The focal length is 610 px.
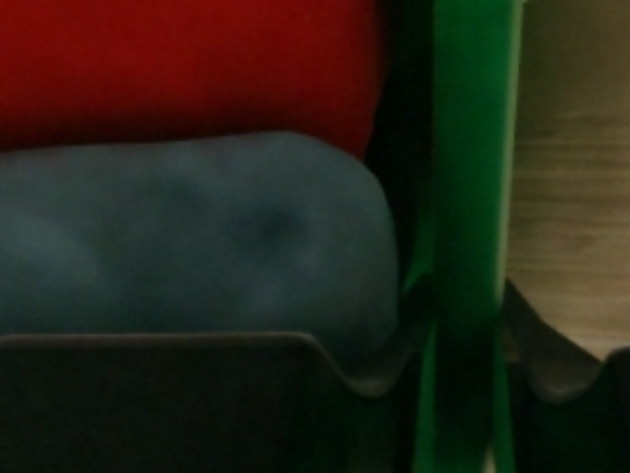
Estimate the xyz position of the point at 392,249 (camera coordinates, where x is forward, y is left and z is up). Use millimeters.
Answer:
(93, -12, -2)

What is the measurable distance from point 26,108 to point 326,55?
3.4cm

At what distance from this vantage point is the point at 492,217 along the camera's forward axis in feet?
0.323

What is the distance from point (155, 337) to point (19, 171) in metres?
0.032

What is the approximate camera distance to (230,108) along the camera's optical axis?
3.16 inches

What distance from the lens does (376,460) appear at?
0.214 ft

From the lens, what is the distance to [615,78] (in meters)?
0.134

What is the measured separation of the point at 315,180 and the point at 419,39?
0.293 ft

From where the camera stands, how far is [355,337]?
0.280 feet

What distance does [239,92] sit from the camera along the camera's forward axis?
8.0cm

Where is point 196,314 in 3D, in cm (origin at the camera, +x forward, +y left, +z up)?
(6.7, 1.1, -0.8)

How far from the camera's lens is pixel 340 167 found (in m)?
0.083

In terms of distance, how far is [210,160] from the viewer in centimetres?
7.2

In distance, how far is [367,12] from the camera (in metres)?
0.086

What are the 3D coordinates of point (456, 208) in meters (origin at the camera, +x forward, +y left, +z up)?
(0.099, -0.024, 0.005)
